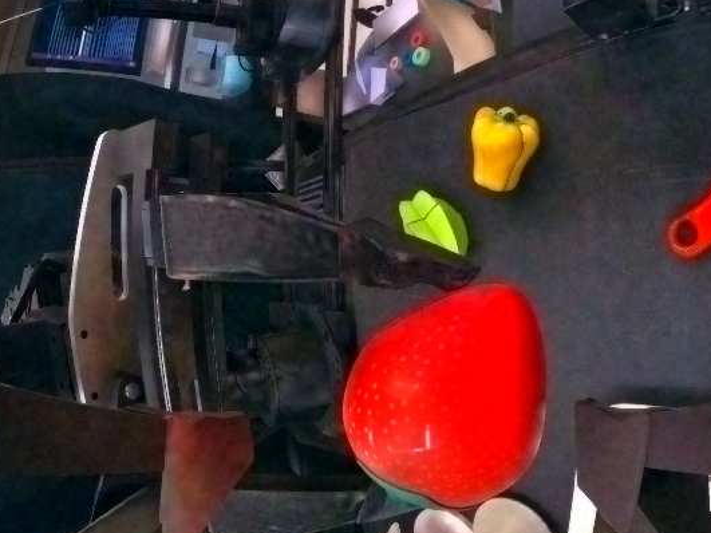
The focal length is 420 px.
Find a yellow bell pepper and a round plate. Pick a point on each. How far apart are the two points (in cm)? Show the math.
Yellow bell pepper: at (504, 149), depth: about 26.8 cm
Round plate: at (516, 526), depth: about 32.3 cm
Offset across the image: about 31.3 cm
Depth offset = 32.3 - 26.8 = 5.5 cm
Distance = sqrt(offset across the image^2 + depth offset^2) = sqrt(31.3^2 + 5.5^2) = 31.8 cm
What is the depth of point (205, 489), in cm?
6.2
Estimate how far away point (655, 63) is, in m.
0.216
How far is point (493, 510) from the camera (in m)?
0.339
